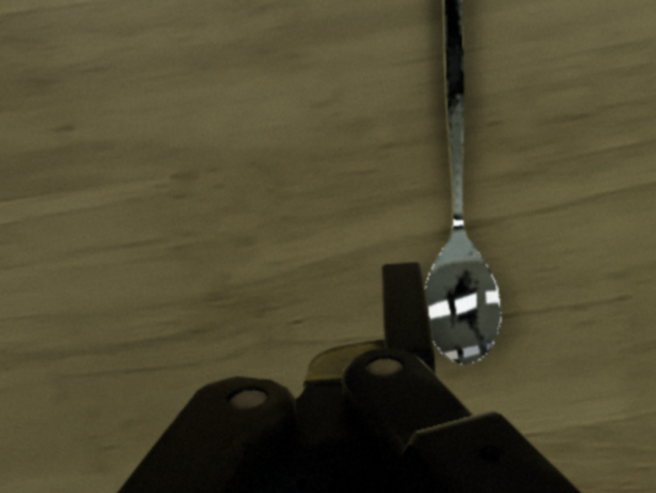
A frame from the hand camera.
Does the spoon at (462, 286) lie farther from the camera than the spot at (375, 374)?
yep
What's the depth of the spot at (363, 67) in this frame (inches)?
9.8
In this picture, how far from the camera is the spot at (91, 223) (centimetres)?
26.5
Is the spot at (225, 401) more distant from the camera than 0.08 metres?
yep
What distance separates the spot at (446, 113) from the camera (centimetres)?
24.9
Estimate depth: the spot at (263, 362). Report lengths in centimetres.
27.9
